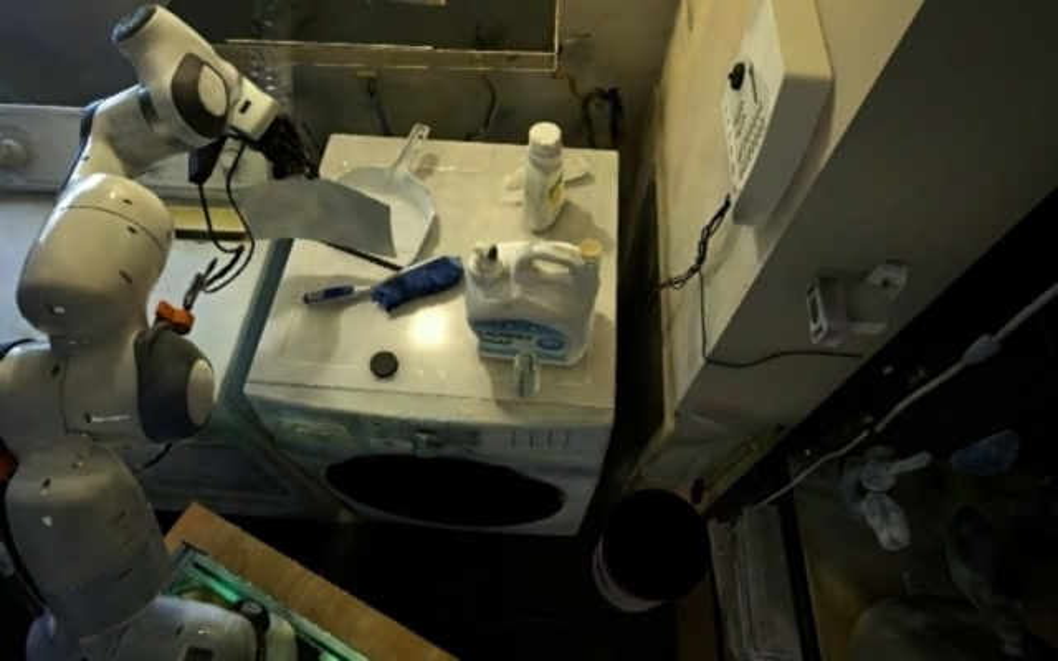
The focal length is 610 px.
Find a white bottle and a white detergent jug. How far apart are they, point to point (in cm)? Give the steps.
White bottle: at (536, 199), depth ≈ 122.1 cm
White detergent jug: at (562, 299), depth ≈ 99.6 cm
Gap in the image plane ≈ 21.7 cm
Depth gap = 122.1 - 99.6 = 22.5 cm
Distance = √(gap in the image plane² + depth gap²) = √(21.7² + 22.5²) = 31.3 cm
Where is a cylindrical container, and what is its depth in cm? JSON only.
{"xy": [640, 539], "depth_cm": 148.9}
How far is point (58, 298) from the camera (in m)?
0.547
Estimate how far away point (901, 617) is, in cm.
91.3
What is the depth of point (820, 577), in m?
1.033
